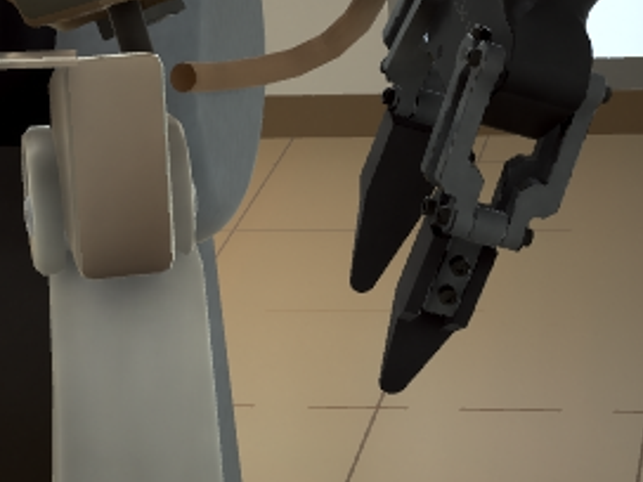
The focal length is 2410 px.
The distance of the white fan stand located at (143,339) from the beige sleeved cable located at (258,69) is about 0.073 metres.
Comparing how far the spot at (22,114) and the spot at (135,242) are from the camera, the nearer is the spot at (135,242).
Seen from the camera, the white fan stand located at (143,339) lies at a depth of 0.604 metres.
